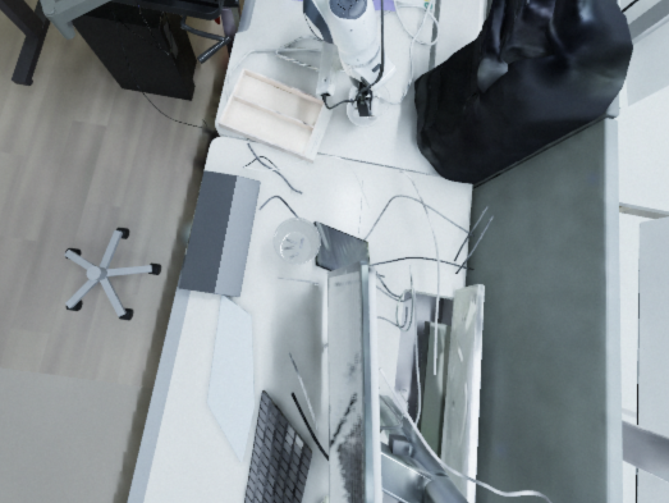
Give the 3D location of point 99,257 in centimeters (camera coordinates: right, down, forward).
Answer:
(-109.9, 2.4, 143.7)

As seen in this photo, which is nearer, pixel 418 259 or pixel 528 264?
pixel 528 264

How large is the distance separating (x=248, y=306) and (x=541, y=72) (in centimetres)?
78.4

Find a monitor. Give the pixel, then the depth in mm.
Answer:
[363, 457], 427 mm

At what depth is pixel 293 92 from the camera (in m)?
0.919

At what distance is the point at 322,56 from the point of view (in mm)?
764

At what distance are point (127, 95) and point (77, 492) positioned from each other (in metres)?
1.792

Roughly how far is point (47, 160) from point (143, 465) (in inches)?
58.14

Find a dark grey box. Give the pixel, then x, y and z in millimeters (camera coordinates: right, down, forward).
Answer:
(215, 224), at (-305, -71, 803)

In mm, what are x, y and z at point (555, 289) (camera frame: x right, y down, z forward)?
(402, 66, 669)

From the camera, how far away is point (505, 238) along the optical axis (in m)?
0.834

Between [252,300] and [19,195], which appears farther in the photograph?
[19,195]

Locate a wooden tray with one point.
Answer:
[287,115]

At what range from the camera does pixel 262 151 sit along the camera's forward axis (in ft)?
2.947

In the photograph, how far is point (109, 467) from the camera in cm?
136.8

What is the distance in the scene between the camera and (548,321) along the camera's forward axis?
67.7 cm

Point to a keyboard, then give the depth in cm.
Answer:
[288, 460], 80.7 cm

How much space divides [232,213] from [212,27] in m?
1.442

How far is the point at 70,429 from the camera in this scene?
53.29 inches

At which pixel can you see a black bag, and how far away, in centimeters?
(559, 8), 58.4 centimeters

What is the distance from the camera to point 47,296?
4.534 feet

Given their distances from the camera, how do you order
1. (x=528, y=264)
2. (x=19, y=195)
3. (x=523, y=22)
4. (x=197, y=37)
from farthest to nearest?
(x=197, y=37) > (x=19, y=195) > (x=528, y=264) > (x=523, y=22)

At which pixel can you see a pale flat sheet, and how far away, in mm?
(236, 387), 810 mm
